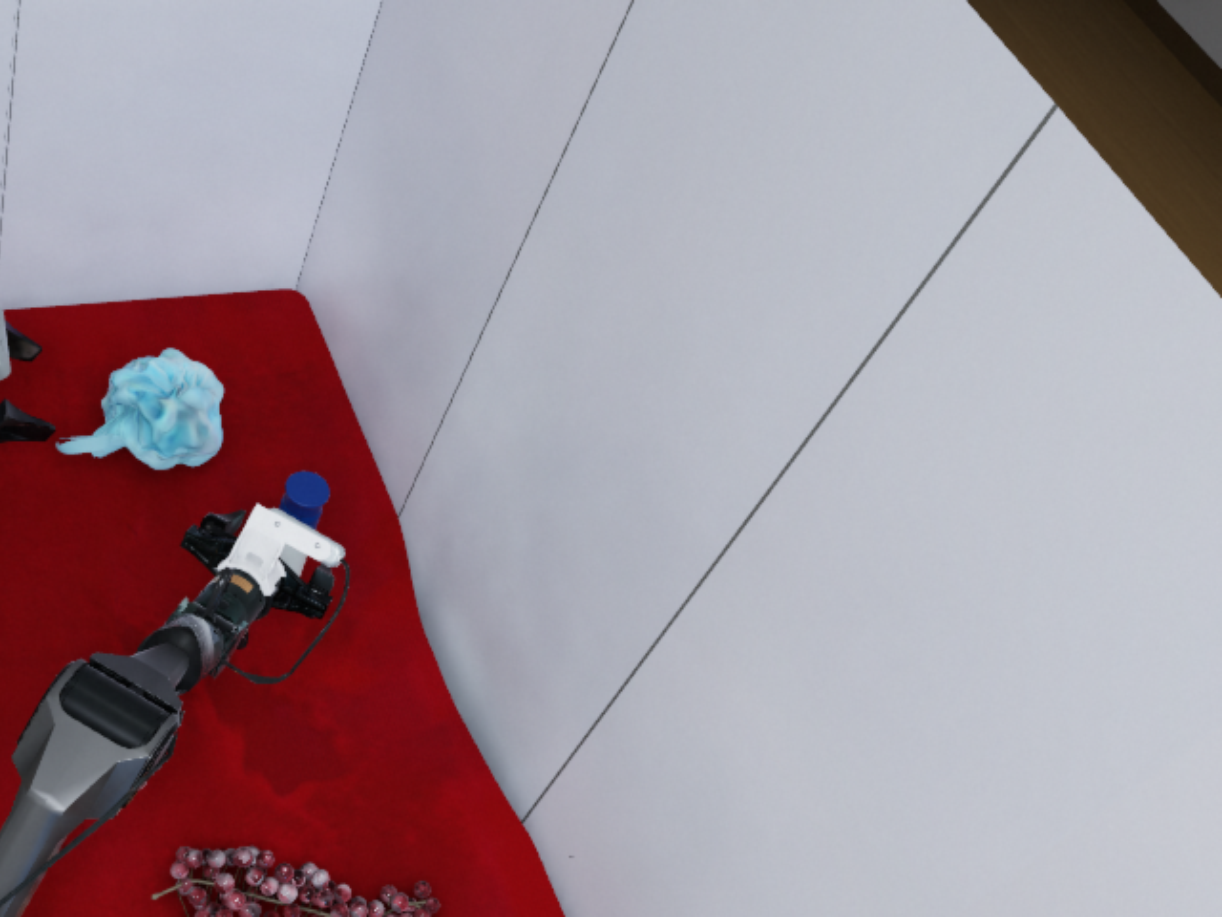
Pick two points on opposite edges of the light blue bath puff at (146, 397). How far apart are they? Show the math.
Actual size ≈ 11.9 cm
Opposite edges: (136, 458), (153, 357)
Apparent size = √((153 − 136)² + (458 − 357)²) = 102 px
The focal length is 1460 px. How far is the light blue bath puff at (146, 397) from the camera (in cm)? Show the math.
Depth = focal length × actual size / apparent size = 1460 × 11.9 / 102 = 170.3 cm
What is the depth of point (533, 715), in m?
1.561
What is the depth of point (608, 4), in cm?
127.5
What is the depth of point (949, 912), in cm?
104.1
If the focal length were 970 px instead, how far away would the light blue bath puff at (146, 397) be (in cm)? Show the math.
Depth = focal length × actual size / apparent size = 970 × 11.9 / 102 = 113.2 cm
